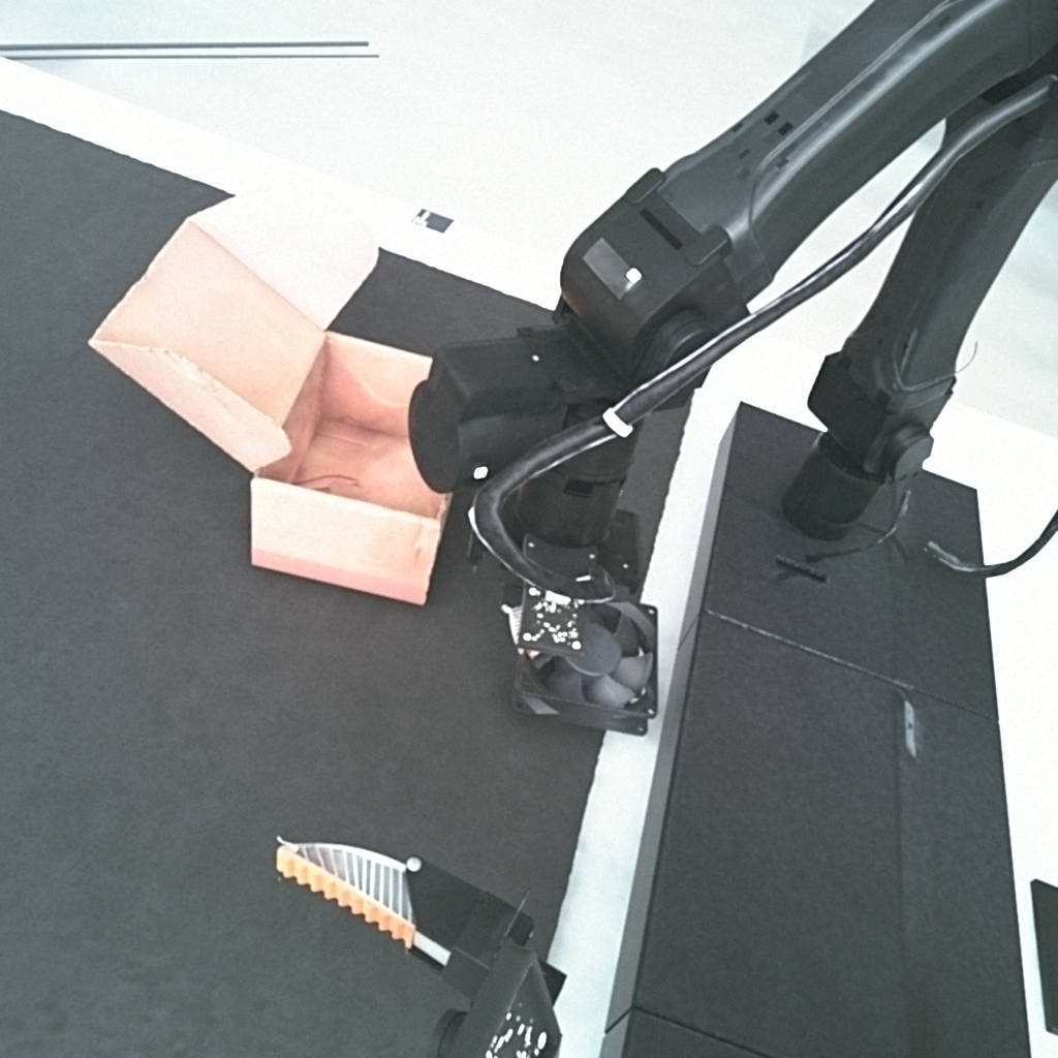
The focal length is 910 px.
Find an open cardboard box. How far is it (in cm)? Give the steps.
Pixel: (352, 507)
Opposite edges: (183, 223), (434, 560)
Size in the image = √((434 − 183)² + (560 − 223)²) = 420 px
Real size ≈ 29.5 cm
Distance = focal length × real size ÷ size in the image = 910 × 29.5 ÷ 420 = 63.9 cm
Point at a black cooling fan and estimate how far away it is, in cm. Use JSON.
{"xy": [608, 662], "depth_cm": 60.3}
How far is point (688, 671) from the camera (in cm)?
62.2
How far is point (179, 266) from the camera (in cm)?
61.1
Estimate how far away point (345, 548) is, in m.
0.617
